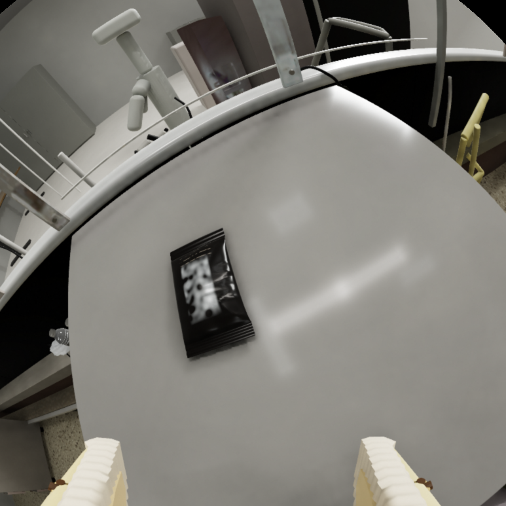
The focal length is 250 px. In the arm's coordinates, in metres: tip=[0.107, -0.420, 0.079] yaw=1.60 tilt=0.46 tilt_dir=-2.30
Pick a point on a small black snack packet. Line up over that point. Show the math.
Small black snack packet: at (208, 322)
Spot straight below the gripper: (278, 424)
Gap right in the picture ≈ -0.057 m
Gap up in the picture ≈ 0.089 m
Picture right, in the arm's axes = (cos(yaw), sin(yaw)) = (cos(1.60), sin(1.60)) = (-0.029, 1.000)
Picture up, in the arm's axes = (-sin(yaw), cos(yaw)) = (-1.000, -0.029)
Move = gap right · picture right + gap up · picture up = -0.057 · (-0.029, 1.000) + 0.089 · (-1.000, -0.029) = (-0.087, -0.060) m
Goal = tip + move = (0.107, -0.420) + (-0.087, -0.060) = (0.020, -0.480) m
Length of the move = √((-0.087)² + (-0.060)²) = 0.106 m
Lined up to begin with (within 0.02 m)? 0.106 ≥ 0.02, so no
